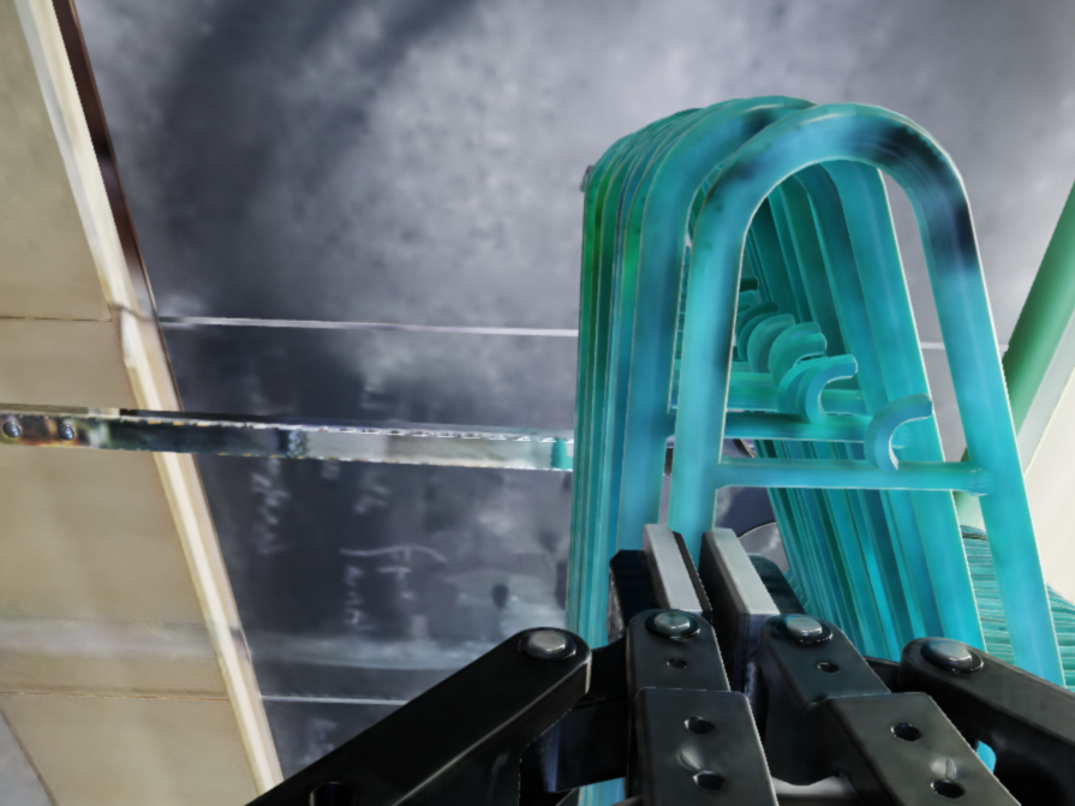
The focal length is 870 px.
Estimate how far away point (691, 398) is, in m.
0.150
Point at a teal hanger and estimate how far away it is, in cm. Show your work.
Position in the image: (702, 333)
Opposite edges: (673, 449), (1006, 383)
Span in the image = sqrt((1006 - 673)^2 + (449 - 383)^2) = 339 px
Physical span: about 5.8 cm
Distance from the camera = focal length * physical span / span in the image = 870 * 5.8 / 339 = 14.9 cm
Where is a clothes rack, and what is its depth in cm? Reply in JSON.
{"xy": [276, 436], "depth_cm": 61.9}
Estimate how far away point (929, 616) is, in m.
0.200
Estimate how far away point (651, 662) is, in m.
0.113
